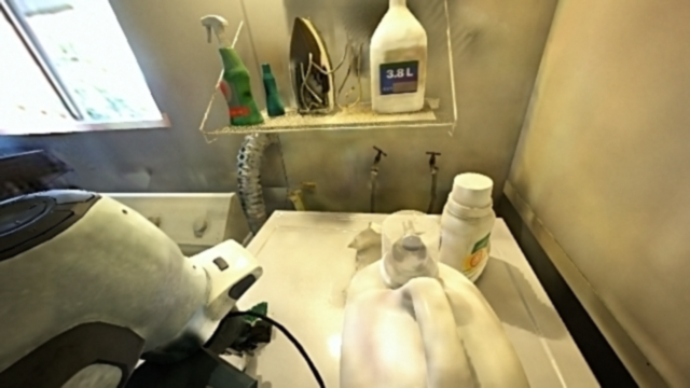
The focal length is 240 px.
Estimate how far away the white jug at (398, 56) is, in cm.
59.1
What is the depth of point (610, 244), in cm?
44.6
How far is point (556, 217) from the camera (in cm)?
59.9
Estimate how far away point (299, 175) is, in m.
1.058
